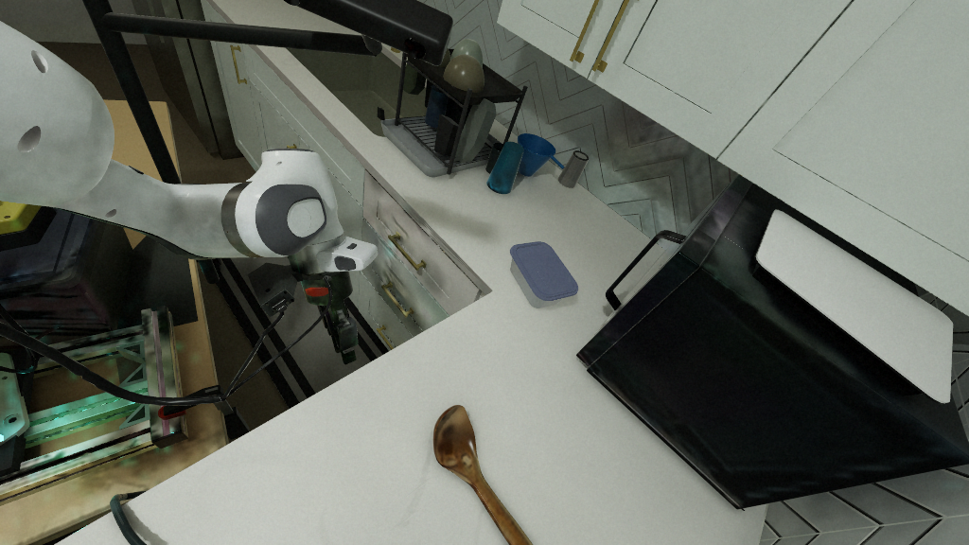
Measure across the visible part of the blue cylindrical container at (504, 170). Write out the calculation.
True size ≈ 15.2 cm
Edges: (496, 192), (516, 142)
Size in the image = √((516 - 496)² + (192 - 142)²) = 54 px
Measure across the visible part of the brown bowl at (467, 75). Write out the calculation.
True size ≈ 10.1 cm
Edges: (446, 66), (484, 78)
Size in the image = √((484 - 446)² + (78 - 66)²) = 40 px
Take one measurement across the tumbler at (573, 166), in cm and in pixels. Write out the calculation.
True size ≈ 12.3 cm
Edges: (564, 186), (581, 152)
Size in the image = √((581 - 564)² + (186 - 152)²) = 38 px
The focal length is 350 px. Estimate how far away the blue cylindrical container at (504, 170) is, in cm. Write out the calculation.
Depth = focal length · true size / size in the image = 350 · 15.2 / 54 = 98.5 cm
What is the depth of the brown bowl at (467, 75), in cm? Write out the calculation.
Depth = focal length · true size / size in the image = 350 · 10.1 / 40 = 88.4 cm
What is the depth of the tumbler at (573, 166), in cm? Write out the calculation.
Depth = focal length · true size / size in the image = 350 · 12.3 / 38 = 113.3 cm
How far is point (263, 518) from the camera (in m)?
0.423
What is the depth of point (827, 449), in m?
0.464
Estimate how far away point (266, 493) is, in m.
0.440
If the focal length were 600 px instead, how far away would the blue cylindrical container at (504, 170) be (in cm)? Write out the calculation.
Depth = focal length · true size / size in the image = 600 · 15.2 / 54 = 168.9 cm
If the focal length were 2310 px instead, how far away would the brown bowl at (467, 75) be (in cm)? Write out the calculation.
Depth = focal length · true size / size in the image = 2310 · 10.1 / 40 = 583.3 cm
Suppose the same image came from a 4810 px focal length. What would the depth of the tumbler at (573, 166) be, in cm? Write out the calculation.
Depth = focal length · true size / size in the image = 4810 · 12.3 / 38 = 1556.9 cm
